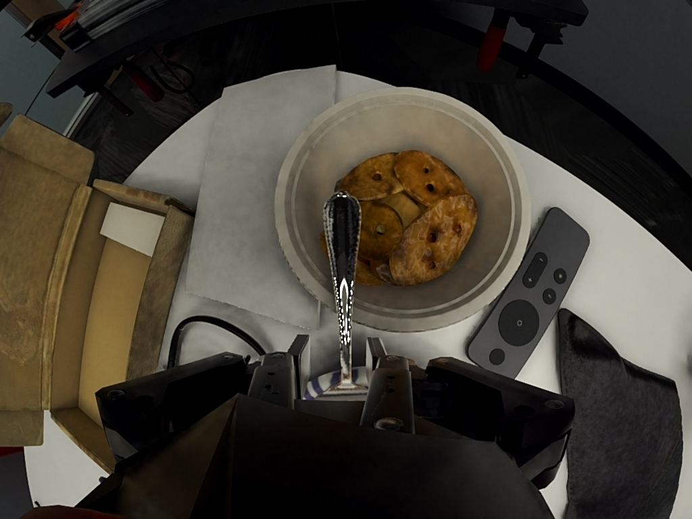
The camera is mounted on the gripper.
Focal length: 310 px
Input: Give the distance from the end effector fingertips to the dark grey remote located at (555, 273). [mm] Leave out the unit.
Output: 170
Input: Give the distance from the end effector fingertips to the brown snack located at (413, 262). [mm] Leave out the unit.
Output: 81
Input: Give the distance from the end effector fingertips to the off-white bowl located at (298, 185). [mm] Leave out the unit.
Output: 102
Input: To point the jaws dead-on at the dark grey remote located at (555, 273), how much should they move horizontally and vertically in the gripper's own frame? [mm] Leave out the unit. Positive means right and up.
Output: [161, 38]
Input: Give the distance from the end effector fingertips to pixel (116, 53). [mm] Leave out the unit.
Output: 336
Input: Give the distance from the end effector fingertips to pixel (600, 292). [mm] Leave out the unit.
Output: 219
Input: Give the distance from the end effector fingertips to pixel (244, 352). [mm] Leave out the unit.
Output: 104
